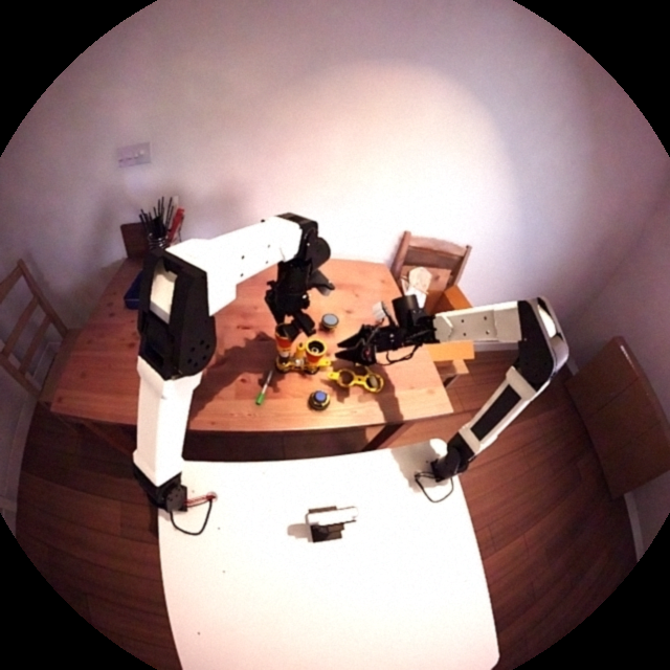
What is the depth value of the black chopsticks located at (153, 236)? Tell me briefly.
It's 0.708m away.

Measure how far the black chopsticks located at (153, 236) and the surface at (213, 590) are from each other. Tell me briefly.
Close to 1.008m.

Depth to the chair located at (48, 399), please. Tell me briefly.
About 0.614m from the camera.

